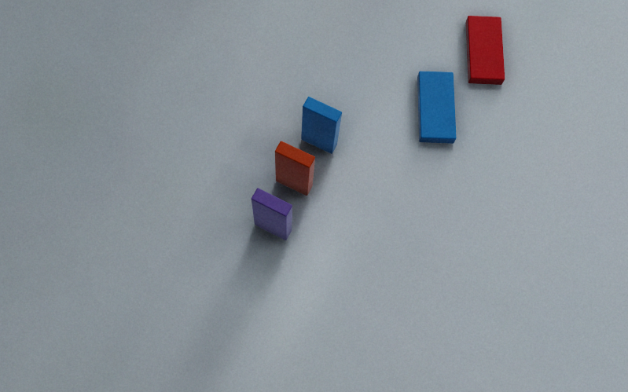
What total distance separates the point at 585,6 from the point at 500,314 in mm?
208

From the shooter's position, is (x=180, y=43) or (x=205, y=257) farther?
(x=180, y=43)

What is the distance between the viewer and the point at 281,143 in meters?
0.397

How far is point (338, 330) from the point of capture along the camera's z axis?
0.410 m

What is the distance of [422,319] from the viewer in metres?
0.414

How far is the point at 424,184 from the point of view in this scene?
0.440 m

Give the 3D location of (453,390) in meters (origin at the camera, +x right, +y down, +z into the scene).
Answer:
(0.072, 0.100, 0.402)

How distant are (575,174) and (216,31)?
0.231m

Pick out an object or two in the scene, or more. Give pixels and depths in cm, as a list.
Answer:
- blue domino [327,126]: 41.2 cm
- purple domino [271,206]: 38.5 cm
- orange-red domino [294,174]: 41.3 cm
- red domino [482,36]: 46.7 cm

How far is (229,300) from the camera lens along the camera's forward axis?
1.356 ft

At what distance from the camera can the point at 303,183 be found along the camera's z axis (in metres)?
0.418

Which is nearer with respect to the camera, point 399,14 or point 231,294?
point 231,294

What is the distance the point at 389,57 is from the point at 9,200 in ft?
0.792

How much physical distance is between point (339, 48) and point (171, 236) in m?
0.156

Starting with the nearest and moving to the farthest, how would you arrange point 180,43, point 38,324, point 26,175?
point 38,324 < point 26,175 < point 180,43

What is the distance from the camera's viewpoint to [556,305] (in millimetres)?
419

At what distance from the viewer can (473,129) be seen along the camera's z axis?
0.453 metres

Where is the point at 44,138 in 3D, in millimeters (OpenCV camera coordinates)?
(-160, -34, 441)
